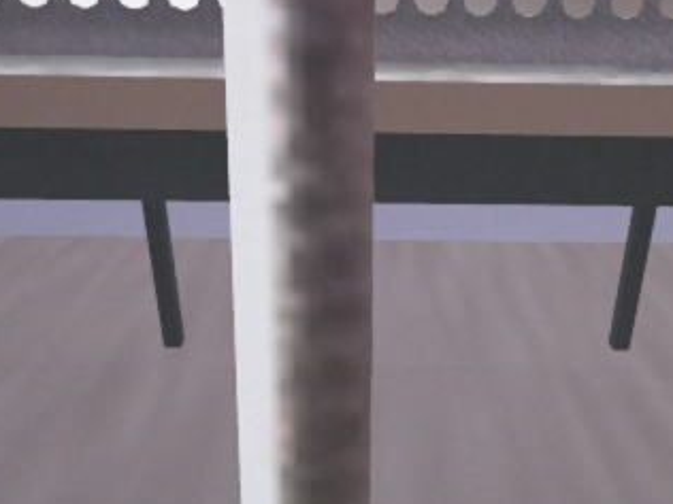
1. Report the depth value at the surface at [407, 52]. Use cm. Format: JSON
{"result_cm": 29.4}
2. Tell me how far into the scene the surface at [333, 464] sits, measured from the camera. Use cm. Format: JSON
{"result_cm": 22.1}
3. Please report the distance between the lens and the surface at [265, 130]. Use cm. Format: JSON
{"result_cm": 20.8}
